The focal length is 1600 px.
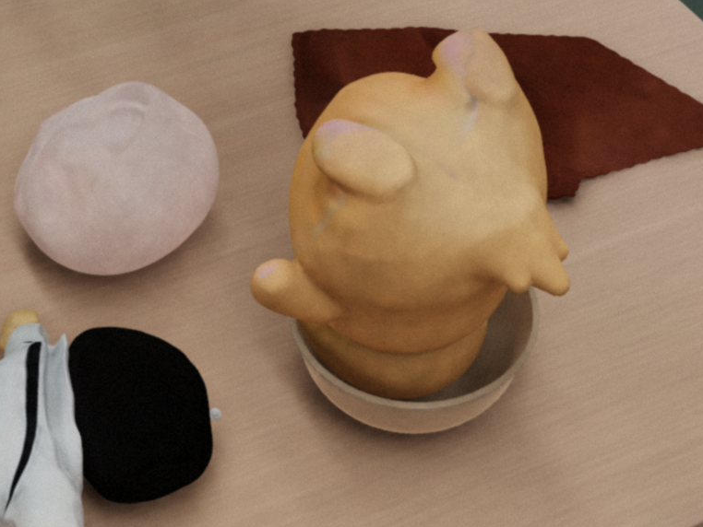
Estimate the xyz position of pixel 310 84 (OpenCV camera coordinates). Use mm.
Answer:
(-23, -101, 904)

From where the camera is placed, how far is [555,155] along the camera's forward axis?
2.829 feet

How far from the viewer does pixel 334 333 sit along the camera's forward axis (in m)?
0.703

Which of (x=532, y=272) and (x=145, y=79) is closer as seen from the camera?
(x=532, y=272)

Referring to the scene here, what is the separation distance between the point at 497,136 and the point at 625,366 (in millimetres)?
196

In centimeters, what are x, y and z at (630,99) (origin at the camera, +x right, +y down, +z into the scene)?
(15.7, -9.2, 90.2)

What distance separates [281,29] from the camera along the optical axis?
937 millimetres

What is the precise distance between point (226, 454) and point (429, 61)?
11.48 inches

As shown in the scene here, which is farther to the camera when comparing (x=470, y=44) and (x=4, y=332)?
(x=4, y=332)

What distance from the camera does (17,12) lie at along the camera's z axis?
941 millimetres

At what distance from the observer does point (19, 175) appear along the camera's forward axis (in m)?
0.781

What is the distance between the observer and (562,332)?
0.790 m

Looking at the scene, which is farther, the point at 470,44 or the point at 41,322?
the point at 41,322

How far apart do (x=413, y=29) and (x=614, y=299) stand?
0.223m

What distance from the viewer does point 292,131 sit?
0.880 meters

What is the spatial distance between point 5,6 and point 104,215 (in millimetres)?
255

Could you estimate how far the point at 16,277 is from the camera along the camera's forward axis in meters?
0.805
